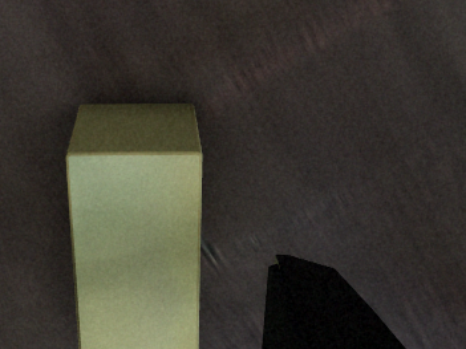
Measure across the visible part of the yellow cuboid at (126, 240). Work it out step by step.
Real size: about 2.8 cm
Opposite edges: (72, 240), (200, 240)
Size in the image = 200 - 72 = 128 px
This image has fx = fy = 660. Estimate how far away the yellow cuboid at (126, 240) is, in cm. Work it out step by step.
Depth = focal length * real size / size in the image = 660 * 2.8 / 128 = 14.4 cm
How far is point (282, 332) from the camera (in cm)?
10.7
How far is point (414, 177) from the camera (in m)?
0.170
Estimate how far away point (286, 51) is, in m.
0.157
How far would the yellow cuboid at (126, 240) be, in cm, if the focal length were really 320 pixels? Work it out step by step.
Depth = focal length * real size / size in the image = 320 * 2.8 / 128 = 7.0 cm
